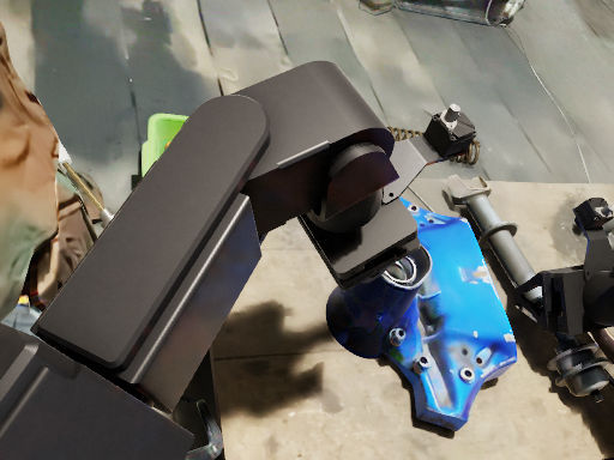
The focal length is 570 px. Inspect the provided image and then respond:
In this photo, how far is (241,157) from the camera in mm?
275

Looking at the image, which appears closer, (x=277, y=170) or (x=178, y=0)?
(x=277, y=170)

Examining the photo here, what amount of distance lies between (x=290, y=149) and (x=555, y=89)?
1395 millimetres

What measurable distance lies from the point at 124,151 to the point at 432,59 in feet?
2.700

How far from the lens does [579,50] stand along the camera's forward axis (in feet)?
5.400

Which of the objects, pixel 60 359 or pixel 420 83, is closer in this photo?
pixel 60 359

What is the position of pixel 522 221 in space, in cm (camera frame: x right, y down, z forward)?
(30.6, -1.3, 80.3)

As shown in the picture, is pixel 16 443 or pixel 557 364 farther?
pixel 557 364

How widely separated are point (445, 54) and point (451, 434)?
1.118 m

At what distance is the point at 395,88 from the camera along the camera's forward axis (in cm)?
130.8

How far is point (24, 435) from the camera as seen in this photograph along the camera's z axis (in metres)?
0.193

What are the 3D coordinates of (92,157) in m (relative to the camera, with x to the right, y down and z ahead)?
(-0.366, -0.124, 0.967)

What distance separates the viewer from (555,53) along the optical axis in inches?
63.05

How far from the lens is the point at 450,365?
0.559 m

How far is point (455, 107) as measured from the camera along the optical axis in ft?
1.282

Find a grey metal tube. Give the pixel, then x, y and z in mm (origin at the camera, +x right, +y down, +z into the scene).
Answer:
(498, 240), at (241, 13, 714)

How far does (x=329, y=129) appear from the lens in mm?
296

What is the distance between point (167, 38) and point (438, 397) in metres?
0.979
